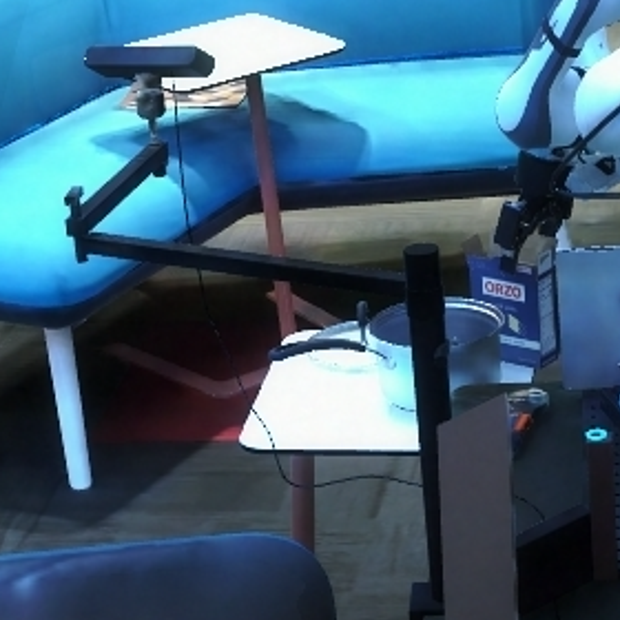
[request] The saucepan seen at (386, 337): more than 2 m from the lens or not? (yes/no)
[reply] Yes
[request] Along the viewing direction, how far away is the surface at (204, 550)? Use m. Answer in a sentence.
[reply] In this image, the depth of the surface at (204, 550) is roughly 2.61 m.
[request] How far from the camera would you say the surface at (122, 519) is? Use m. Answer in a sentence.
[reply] From where the picture was taken, the surface at (122, 519) is about 4.53 m away.
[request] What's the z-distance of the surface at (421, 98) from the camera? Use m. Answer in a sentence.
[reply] The camera is separated from the surface at (421, 98) by 5.19 m.
